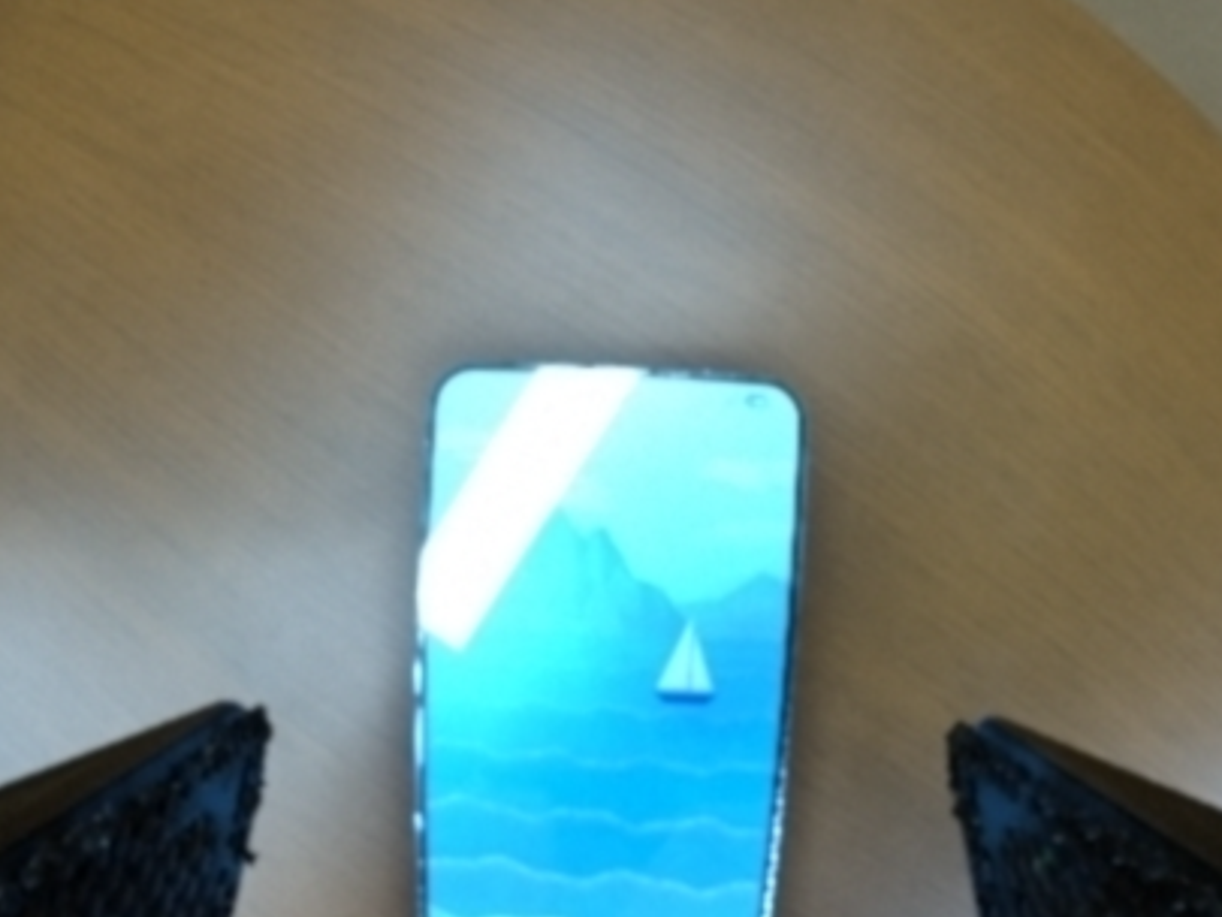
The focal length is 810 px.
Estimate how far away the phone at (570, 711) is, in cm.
15.3
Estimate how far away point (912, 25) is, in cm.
16.0
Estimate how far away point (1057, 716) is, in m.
0.160
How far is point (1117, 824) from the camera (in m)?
0.063
